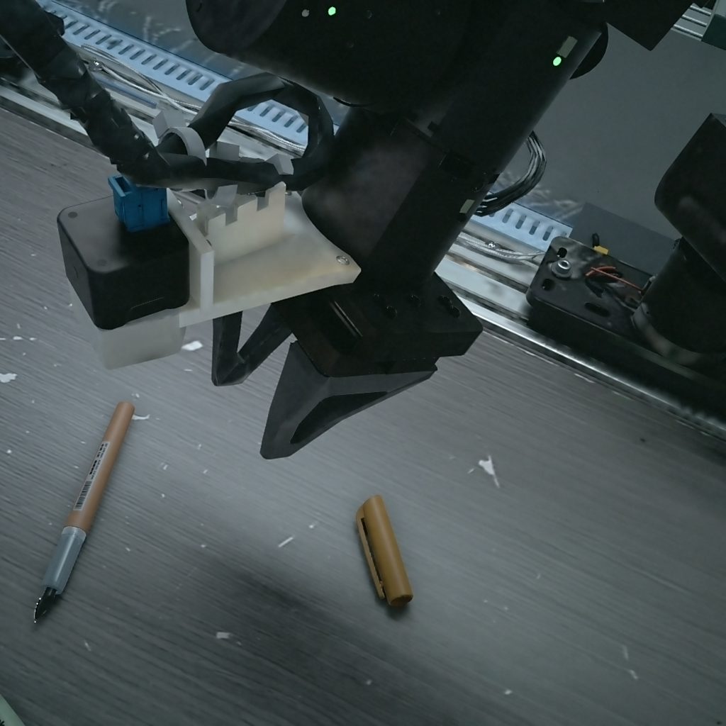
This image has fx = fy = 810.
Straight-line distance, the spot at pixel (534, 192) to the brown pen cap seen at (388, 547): 34 centimeters.
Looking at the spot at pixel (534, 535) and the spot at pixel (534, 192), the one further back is the spot at pixel (534, 192).
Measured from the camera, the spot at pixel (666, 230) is 64 centimeters away.
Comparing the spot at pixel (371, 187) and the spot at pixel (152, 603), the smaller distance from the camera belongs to the spot at pixel (371, 187).
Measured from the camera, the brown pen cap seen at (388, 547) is 42 centimeters away.
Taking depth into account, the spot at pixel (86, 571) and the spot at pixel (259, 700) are 11 centimeters apart.
